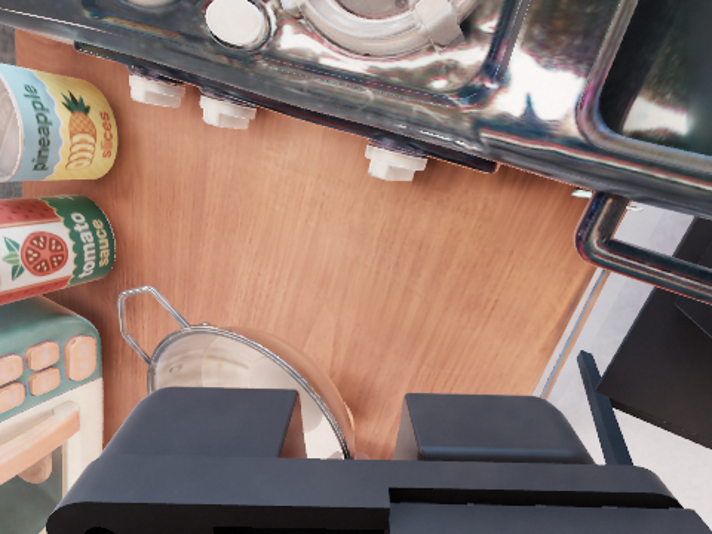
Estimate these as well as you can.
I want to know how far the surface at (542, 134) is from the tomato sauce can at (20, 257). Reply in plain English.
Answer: In the real scene, the surface at (542, 134) and the tomato sauce can at (20, 257) are separated by 11.0 inches, point to point.
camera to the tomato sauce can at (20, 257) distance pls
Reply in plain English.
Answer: Measured from the camera, the tomato sauce can at (20, 257) is 9.0 inches away.
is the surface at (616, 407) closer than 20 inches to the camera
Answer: No
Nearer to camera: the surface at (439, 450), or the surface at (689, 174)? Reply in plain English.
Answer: Looking at the surface at (439, 450) and the surface at (689, 174), what sits nearer the lens is the surface at (439, 450).
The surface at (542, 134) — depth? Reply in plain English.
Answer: In this image, the depth of the surface at (542, 134) is roughly 4.9 inches.
